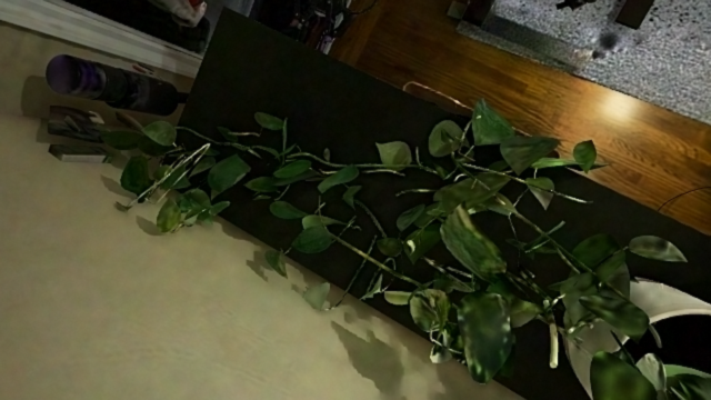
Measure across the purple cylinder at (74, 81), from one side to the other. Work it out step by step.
Real size: about 7.7 cm
Edges: (72, 96), (78, 58)
Size in pixels = sqrt((78 - 72)^2 + (96 - 58)^2) = 38 px
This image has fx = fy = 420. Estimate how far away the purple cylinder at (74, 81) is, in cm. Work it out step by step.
Depth = focal length * real size / size in pixels = 420 * 7.7 / 38 = 85.1 cm
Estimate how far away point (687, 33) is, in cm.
186.3
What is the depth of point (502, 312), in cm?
49.7
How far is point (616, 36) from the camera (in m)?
1.934
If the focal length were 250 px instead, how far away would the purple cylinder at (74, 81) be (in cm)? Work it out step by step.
Depth = focal length * real size / size in pixels = 250 * 7.7 / 38 = 50.7 cm
